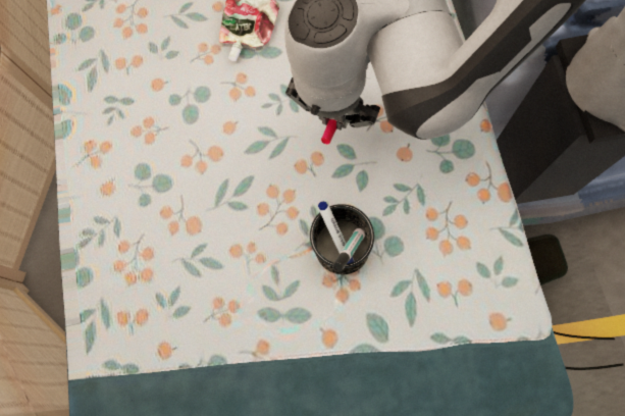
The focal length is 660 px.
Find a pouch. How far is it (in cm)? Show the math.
Location: (258, 11)
Endpoints: (223, 13), (274, 27)
Size in the image = √((274 - 223)² + (27 - 13)²) = 53 px
Actual size ≈ 9.1 cm
Depth = focal length · actual size / size in the image = 660 · 9.1 / 53 = 113.3 cm
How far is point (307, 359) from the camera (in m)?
0.966
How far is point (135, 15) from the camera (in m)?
1.214
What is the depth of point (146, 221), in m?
1.071
